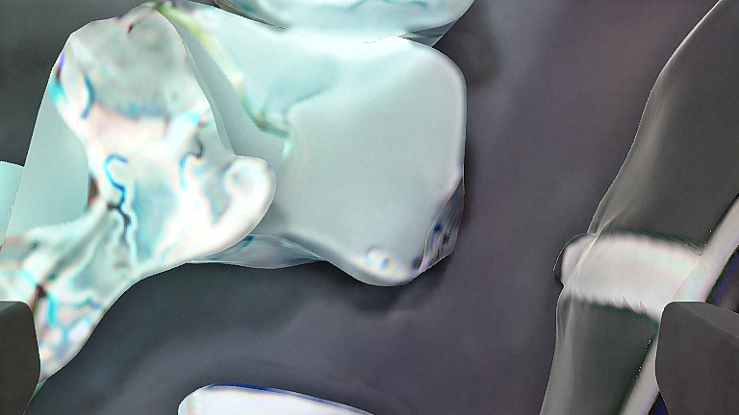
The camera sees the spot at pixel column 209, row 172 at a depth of 15.4 cm.
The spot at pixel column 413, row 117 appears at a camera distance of 17.7 cm.
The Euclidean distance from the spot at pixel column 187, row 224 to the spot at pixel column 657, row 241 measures 10.1 cm.
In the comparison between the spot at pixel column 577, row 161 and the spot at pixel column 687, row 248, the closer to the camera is the spot at pixel column 687, row 248.
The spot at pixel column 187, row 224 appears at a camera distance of 15.6 cm.
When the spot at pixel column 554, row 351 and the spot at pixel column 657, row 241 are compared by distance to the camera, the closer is the spot at pixel column 657, row 241.
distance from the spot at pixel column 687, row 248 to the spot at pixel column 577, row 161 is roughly 6.1 cm
